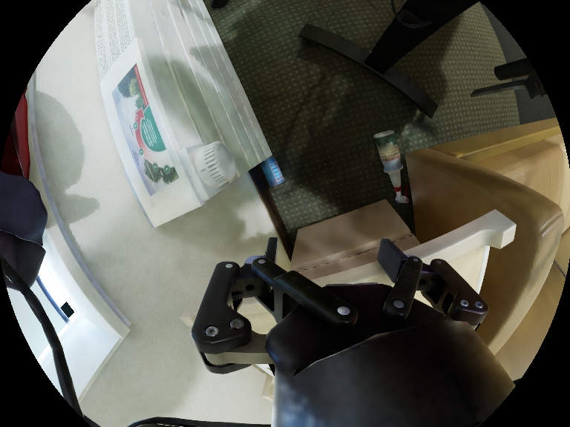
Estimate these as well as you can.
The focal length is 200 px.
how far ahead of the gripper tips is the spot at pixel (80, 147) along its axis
28 mm

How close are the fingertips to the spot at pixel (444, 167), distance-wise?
444 mm

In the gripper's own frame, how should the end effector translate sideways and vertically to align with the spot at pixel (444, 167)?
356 mm right, 76 mm up

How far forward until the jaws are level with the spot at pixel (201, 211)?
256 mm

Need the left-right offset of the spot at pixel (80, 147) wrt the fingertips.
349 mm left

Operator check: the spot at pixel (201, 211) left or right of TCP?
left

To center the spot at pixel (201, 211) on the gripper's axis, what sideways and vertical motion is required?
241 mm left, 49 mm down

